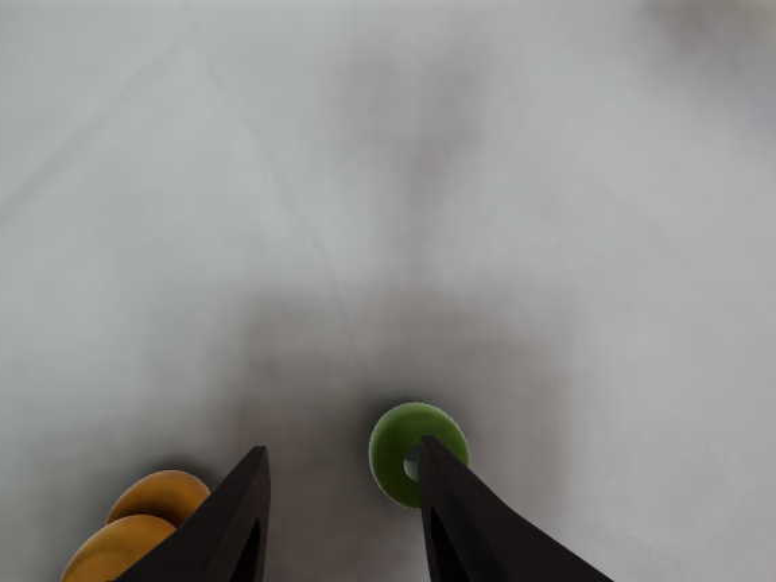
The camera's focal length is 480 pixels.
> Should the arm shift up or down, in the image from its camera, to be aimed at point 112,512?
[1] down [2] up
1
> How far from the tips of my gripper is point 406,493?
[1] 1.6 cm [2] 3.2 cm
2
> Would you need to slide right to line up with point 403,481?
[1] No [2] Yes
2
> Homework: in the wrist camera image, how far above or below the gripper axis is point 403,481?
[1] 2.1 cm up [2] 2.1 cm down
2
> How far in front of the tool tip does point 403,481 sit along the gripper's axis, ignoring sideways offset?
1.4 cm
